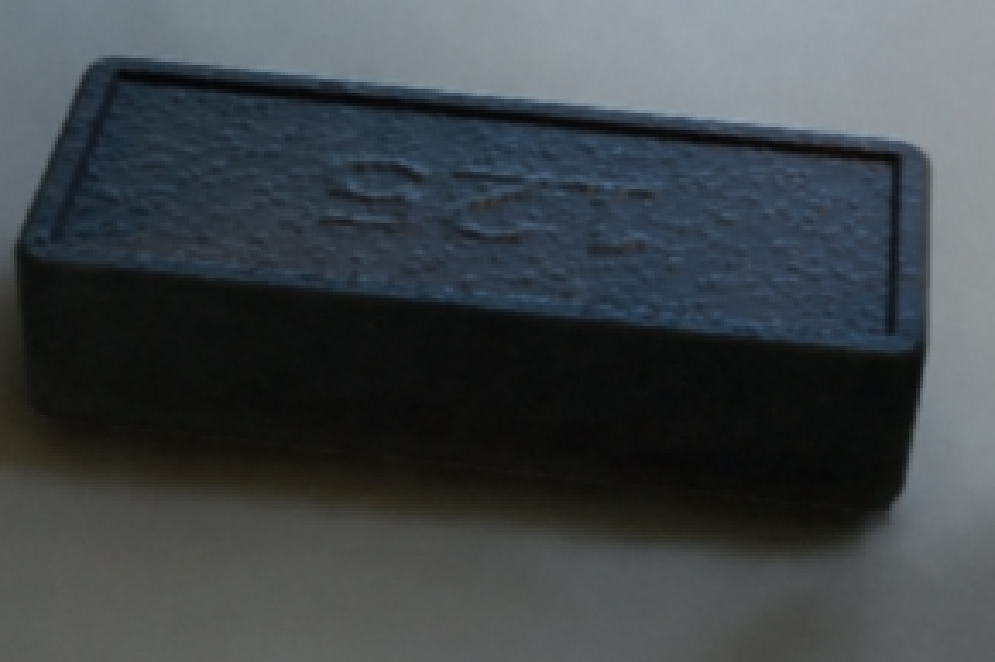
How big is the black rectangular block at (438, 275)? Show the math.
Physical size: about 12.5 cm
Edge pixels: (20, 229), (929, 330)
Size in pixels = sqrt((929 - 20)^2 + (330 - 229)^2) = 915 px
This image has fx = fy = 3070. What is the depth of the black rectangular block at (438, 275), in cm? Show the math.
Depth = focal length * physical size / size in pixels = 3070 * 12.5 / 915 = 41.9 cm
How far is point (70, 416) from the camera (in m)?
0.43
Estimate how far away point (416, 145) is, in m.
0.44
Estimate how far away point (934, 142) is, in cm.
50.0
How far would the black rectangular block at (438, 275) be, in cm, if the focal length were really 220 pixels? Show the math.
Depth = focal length * physical size / size in pixels = 220 * 12.5 / 915 = 3.0 cm
